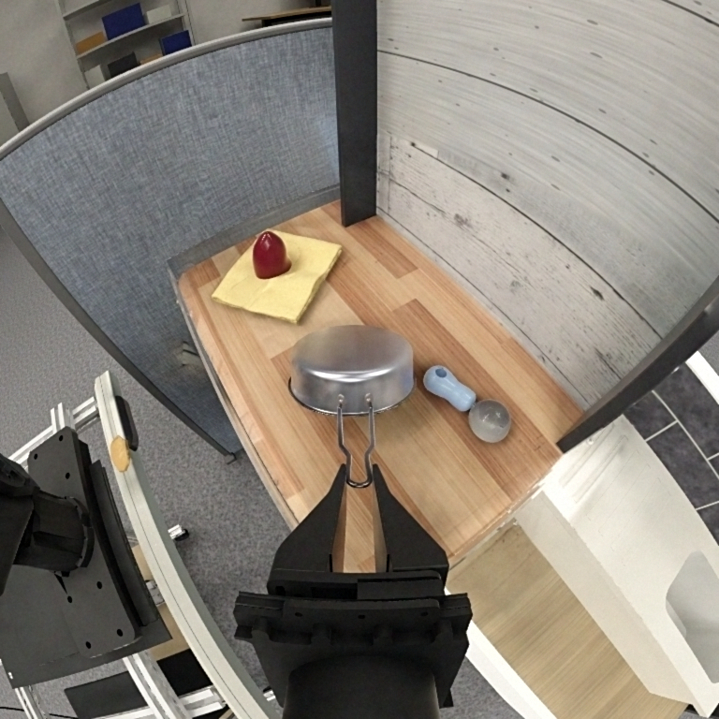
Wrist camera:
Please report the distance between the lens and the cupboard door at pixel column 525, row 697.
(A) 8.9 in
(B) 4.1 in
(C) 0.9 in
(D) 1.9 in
(A) 8.9 in
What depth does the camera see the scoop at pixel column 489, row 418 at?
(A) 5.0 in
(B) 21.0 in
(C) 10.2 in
(C) 10.2 in
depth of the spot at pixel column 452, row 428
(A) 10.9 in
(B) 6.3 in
(A) 10.9 in
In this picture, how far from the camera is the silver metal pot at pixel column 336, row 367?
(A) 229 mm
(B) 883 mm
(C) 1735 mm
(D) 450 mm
(A) 229 mm
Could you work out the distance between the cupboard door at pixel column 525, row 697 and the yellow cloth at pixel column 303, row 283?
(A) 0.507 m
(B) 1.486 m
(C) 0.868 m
(A) 0.507 m
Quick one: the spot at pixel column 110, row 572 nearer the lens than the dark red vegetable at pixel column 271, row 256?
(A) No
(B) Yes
(B) Yes
